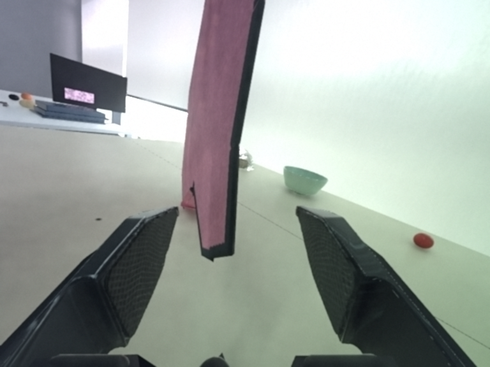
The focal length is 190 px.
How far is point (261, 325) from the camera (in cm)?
16.3
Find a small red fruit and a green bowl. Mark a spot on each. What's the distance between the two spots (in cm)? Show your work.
Small red fruit: at (428, 241), depth ≈ 38.6 cm
Green bowl: at (305, 183), depth ≈ 51.3 cm
Difference across the image ≈ 24.1 cm
Depth difference = 51.3 − 38.6 = 12.7 cm
Straight-line distance = √(difference across the image² + depth difference²) = √(24.1² + 12.7²) = 27.2 cm
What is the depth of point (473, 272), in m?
0.353
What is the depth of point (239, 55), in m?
0.121
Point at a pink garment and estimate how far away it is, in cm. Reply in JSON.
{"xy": [207, 101], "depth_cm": 18.5}
